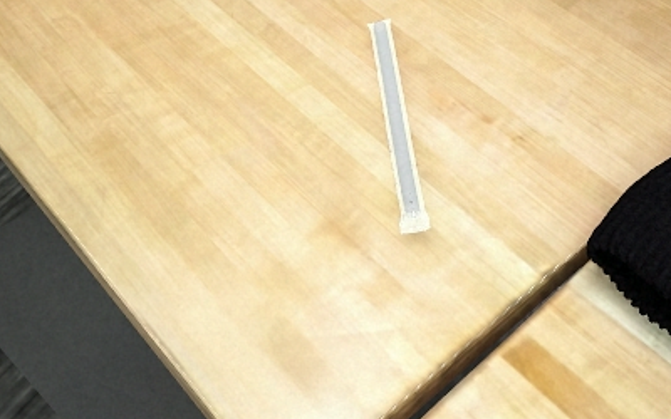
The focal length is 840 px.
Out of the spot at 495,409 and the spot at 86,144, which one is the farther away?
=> spot at 86,144
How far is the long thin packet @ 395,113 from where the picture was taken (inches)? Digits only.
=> 26.9
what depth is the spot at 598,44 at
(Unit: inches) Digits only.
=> 29.3
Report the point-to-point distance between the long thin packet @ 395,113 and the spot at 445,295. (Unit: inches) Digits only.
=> 6.6
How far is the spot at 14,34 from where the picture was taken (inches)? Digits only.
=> 30.1
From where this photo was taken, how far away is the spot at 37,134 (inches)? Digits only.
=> 27.3
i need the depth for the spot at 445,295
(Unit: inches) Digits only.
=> 23.5
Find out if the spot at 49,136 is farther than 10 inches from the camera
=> Yes.
